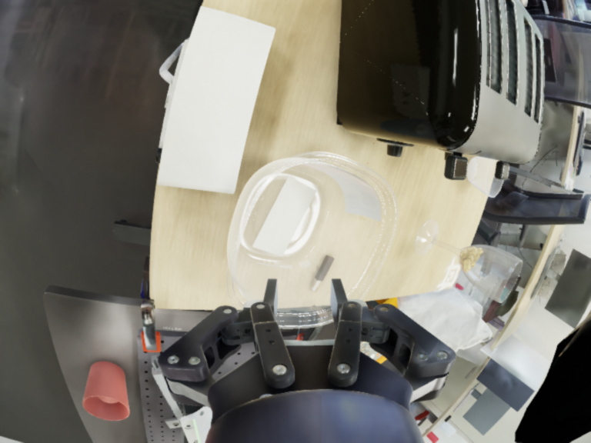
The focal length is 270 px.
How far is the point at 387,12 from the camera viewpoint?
203 millimetres

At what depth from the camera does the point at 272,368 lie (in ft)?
0.315

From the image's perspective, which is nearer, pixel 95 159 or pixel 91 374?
pixel 91 374

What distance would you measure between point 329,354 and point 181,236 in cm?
24.5

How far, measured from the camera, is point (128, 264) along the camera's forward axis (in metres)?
0.973

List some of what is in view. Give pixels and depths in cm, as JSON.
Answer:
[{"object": "wine glass", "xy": [485, 270], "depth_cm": 35.1}, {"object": "white box", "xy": [222, 118], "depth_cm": 22.2}, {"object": "red cup", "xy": [109, 378], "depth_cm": 28.6}]

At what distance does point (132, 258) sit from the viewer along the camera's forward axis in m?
0.974

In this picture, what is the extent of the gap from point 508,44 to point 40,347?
1913 millimetres

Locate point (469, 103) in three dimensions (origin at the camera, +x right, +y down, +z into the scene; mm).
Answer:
(141, -96, 173)

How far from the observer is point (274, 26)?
255 millimetres

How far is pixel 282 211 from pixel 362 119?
0.151m

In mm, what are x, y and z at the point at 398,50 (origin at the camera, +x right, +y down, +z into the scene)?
(96, -161, 205)

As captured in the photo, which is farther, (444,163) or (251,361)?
(444,163)

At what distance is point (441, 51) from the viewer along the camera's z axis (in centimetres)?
16.7

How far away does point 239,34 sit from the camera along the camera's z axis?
0.199 meters

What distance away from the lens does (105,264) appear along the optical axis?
92.5cm

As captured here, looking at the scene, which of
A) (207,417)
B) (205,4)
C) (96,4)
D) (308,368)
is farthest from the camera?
(96,4)

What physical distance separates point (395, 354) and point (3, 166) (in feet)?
4.302
